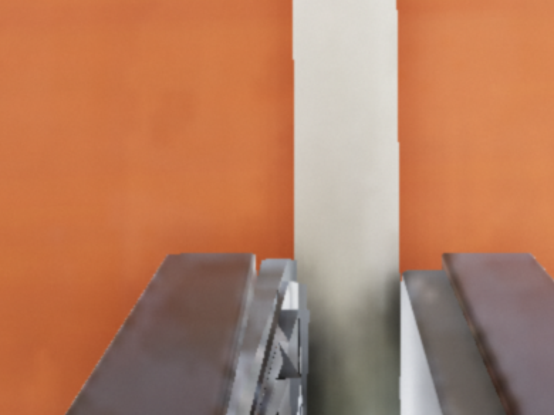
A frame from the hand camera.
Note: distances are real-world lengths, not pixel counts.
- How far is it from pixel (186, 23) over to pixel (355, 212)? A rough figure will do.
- 4 cm or so.
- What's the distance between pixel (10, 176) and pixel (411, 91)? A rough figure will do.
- About 4 cm.
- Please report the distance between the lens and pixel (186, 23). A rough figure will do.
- Around 12 cm.
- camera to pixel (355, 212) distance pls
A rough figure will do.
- It's roughly 8 cm from the lens.
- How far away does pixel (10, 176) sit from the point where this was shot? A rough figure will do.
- The depth is 12 cm.
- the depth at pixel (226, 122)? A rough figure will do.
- The camera is 12 cm from pixel (226, 122).
